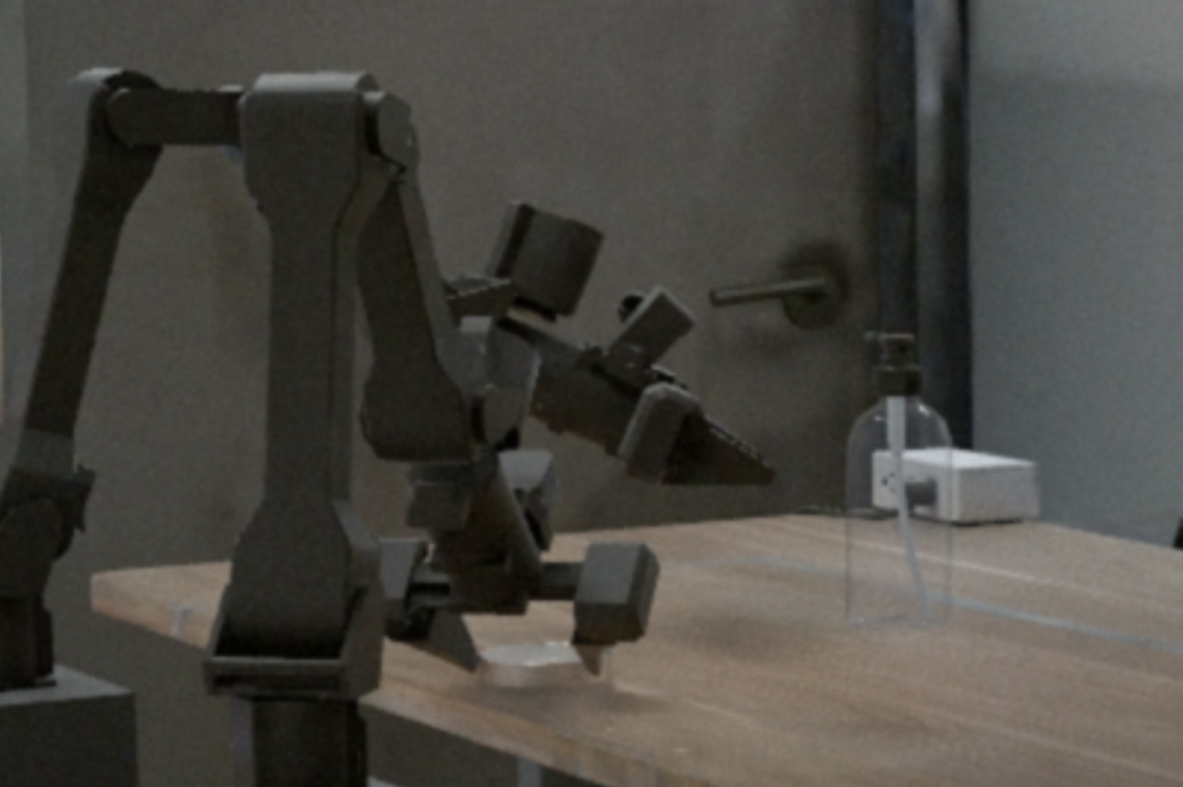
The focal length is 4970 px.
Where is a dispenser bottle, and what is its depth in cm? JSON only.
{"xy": [903, 427], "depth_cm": 323.7}
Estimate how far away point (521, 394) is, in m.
2.942
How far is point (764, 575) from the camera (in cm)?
355.7
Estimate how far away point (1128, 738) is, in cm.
282.2
